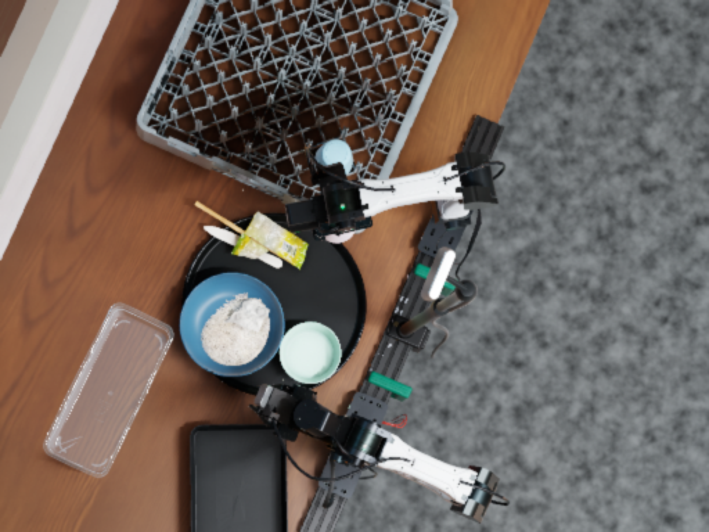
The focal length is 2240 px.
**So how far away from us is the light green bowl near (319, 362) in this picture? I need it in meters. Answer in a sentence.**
The camera is separated from the light green bowl near (319, 362) by 4.36 metres.

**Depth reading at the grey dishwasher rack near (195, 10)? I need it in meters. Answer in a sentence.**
By my estimate, the grey dishwasher rack near (195, 10) is 4.37 metres from the camera.

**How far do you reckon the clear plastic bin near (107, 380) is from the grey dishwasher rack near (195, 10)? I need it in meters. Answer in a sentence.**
As the crow flies, the clear plastic bin near (107, 380) to the grey dishwasher rack near (195, 10) is 0.74 metres.

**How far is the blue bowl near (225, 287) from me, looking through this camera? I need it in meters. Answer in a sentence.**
The blue bowl near (225, 287) has a depth from the camera of 4.35 metres.

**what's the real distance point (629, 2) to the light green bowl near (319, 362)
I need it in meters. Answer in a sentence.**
The distance of point (629, 2) from the light green bowl near (319, 362) is about 1.42 metres.

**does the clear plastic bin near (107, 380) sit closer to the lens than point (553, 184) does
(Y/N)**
Y.

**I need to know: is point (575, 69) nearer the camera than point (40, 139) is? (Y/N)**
N.

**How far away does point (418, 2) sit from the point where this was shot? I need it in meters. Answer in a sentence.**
Seen from the camera, point (418, 2) lies at a depth of 4.45 metres.

